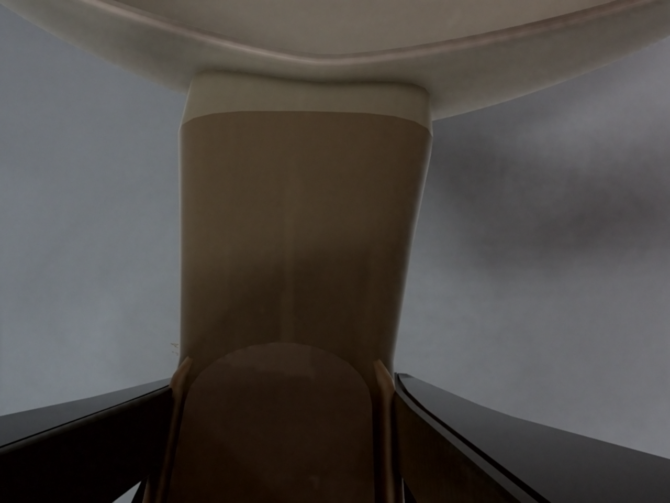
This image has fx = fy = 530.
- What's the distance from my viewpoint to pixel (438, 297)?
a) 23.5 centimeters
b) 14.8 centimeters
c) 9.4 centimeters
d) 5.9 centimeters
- a)
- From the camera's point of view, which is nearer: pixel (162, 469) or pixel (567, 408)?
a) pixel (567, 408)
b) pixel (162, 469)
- b)
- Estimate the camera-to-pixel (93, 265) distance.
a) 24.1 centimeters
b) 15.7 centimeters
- a)
